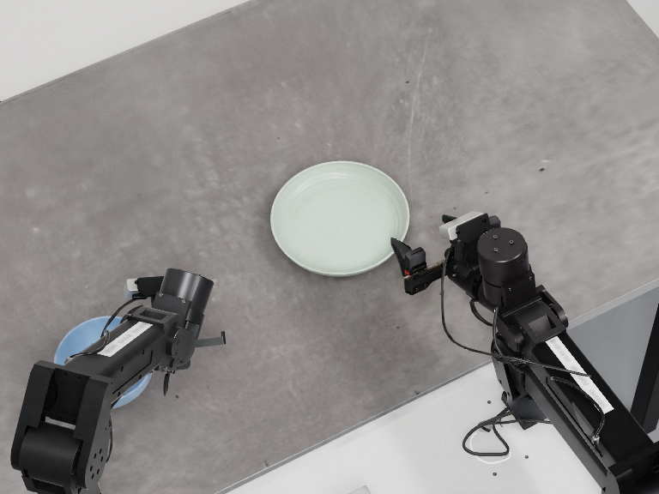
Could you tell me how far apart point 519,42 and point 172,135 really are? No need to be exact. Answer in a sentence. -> A straight line from point 519,42 to point 172,135 would be 0.6 metres long.
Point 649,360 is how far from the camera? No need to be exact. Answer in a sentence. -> From the lens, point 649,360 is about 2.7 metres away.
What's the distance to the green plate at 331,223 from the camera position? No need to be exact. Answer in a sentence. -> The distance between the lens and the green plate at 331,223 is 2.2 metres.
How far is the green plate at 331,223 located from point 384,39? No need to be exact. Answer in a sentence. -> The distance separating the green plate at 331,223 and point 384,39 is roughly 0.4 metres.
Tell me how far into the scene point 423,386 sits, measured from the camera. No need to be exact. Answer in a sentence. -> The depth of point 423,386 is 2.1 metres.
